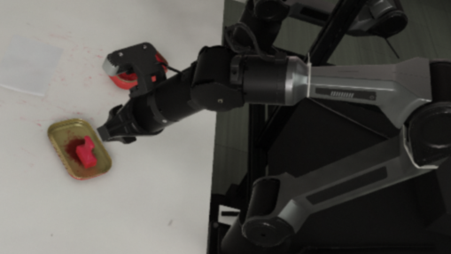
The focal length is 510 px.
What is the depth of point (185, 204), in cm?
93.4
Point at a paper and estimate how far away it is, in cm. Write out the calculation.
Location: (27, 76)
Edges: (4, 55), (52, 76)
Size in the image = √((52 − 4)² + (76 − 55)²) = 52 px
Physical size ≈ 10.4 cm
Depth = focal length × physical size / size in the image = 510 × 10.4 / 52 = 102.0 cm
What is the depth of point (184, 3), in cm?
130.2
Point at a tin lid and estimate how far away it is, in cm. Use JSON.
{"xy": [70, 129], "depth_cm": 96.2}
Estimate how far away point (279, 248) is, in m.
0.80
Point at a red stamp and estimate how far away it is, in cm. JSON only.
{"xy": [89, 161], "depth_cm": 90.7}
